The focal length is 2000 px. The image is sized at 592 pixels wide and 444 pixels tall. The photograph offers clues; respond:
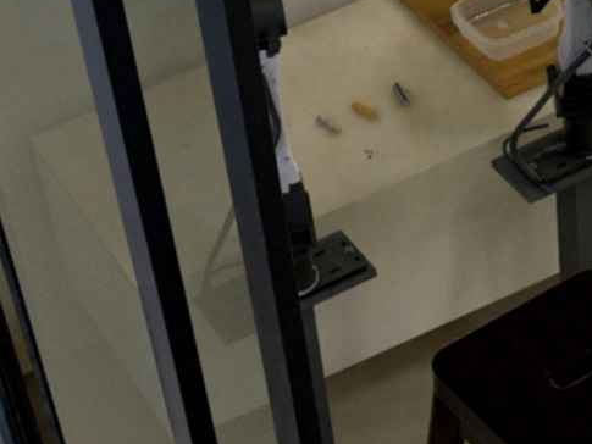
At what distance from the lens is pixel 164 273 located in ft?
4.605

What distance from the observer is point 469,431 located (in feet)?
8.144

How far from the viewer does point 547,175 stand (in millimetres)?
2688

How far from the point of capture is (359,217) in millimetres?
2755

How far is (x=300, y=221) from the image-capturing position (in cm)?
251.9

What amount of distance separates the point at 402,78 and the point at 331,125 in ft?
0.484

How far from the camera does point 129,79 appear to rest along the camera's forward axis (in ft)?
4.236

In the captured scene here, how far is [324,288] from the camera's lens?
8.483 feet

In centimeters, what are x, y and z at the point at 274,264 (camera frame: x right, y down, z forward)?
(-1.5, 2.8, 134.8)

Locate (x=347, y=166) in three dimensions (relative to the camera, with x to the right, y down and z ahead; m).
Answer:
(0.071, -0.077, 2.784)

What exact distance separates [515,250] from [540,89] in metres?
0.251

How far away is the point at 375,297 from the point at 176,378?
55.32 inches

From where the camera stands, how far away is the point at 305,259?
254.8 cm

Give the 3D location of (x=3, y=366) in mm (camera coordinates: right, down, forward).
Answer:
(-413, 204, 2807)

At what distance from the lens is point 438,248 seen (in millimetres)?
2869
